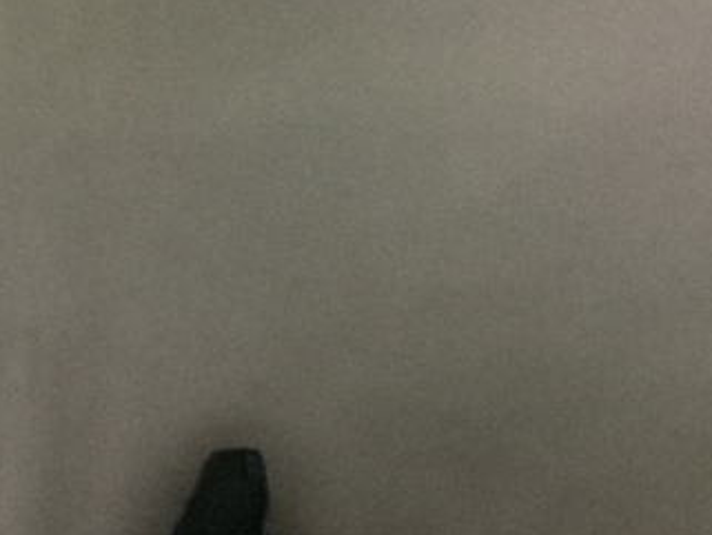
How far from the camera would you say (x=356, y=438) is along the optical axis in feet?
0.42

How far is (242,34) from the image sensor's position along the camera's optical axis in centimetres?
14.8

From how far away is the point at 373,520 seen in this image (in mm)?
124

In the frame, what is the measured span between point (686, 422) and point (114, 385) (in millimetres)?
72

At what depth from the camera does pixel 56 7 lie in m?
0.15

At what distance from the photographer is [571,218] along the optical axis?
0.458 ft

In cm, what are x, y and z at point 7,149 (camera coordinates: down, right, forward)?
(-1.7, -5.0, 14.3)

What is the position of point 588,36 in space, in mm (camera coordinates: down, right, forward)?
(-34, 34, 151)

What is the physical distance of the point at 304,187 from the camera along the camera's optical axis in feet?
0.46

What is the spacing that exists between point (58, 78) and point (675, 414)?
96 millimetres

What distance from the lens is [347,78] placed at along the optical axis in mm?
146

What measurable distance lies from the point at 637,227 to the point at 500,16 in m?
0.04

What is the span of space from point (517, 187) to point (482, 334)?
0.02 meters

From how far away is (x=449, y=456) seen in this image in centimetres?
12.7

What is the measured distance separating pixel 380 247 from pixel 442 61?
3.1cm

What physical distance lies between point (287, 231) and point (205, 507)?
0.05m

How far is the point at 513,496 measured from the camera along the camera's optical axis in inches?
4.94

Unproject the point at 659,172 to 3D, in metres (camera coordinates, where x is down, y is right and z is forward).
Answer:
(-0.013, 0.042, 0.143)
